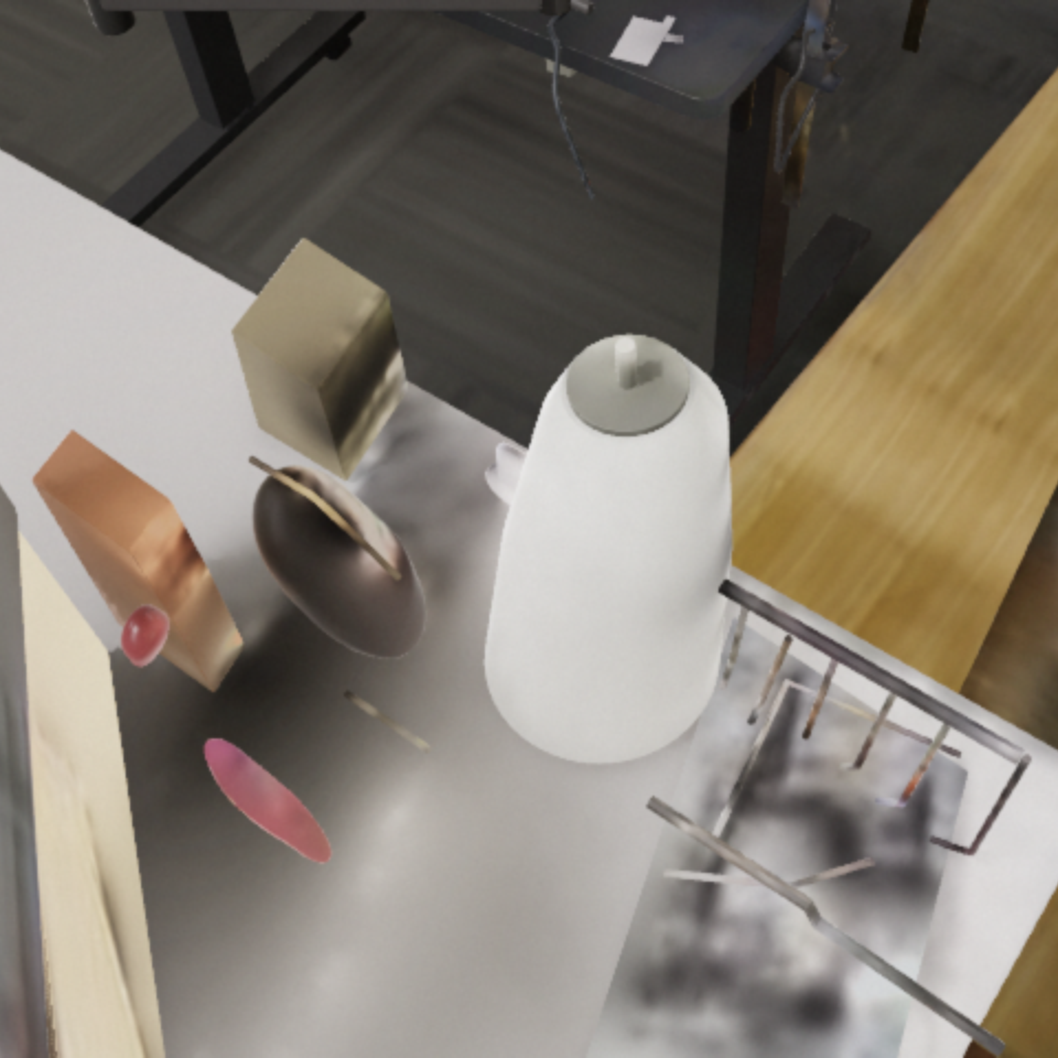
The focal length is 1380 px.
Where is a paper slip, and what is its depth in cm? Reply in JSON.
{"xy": [638, 49], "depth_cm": 118.0}
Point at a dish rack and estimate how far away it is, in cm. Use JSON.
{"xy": [867, 666], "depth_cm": 45.6}
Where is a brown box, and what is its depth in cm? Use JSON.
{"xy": [148, 543], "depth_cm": 49.5}
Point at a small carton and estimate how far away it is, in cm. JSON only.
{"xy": [316, 318], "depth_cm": 60.2}
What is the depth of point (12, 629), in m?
0.461
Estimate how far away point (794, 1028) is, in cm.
50.3
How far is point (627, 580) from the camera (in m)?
0.445
